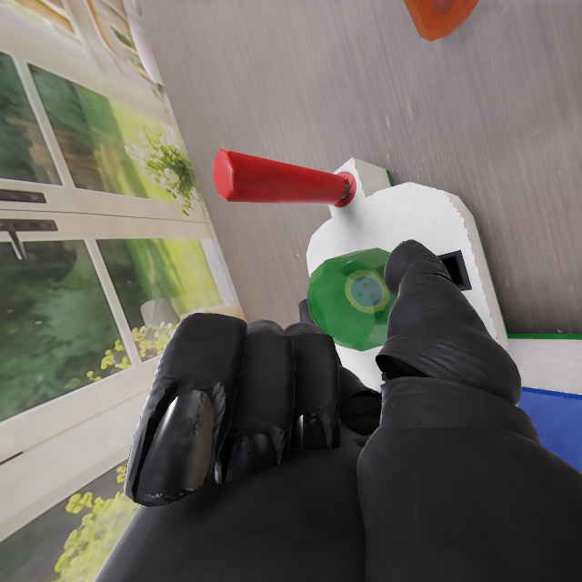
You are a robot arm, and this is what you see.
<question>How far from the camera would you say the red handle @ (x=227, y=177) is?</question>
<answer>About 2.9 inches</answer>
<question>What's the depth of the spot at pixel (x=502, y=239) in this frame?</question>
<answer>About 5.1 inches</answer>
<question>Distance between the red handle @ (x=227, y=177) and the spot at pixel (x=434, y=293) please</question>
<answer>About 3.3 inches</answer>
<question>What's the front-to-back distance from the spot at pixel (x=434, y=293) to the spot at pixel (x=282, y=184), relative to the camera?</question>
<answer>About 1.3 inches</answer>
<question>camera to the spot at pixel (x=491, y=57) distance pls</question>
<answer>About 4.4 inches</answer>
